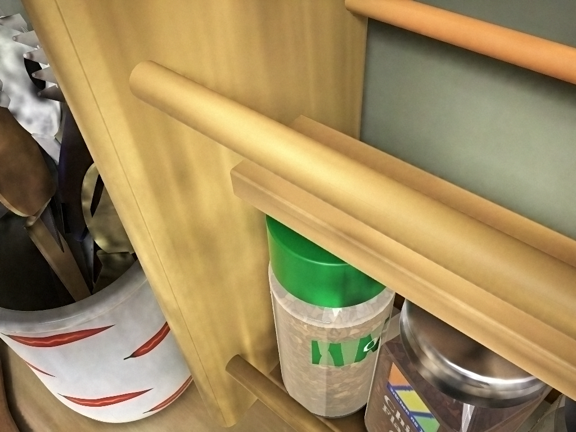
Relative to the point at (512, 7), how far back does the point at (9, 3) sit, in centimeters?
=> 22.5
What's the depth of the dark grey utensil at (50, 220) in this frame, in centimeters?
=> 37.0
Let me know the depth of the point at (372, 158). Report lengths in centimeters.
=> 13.7
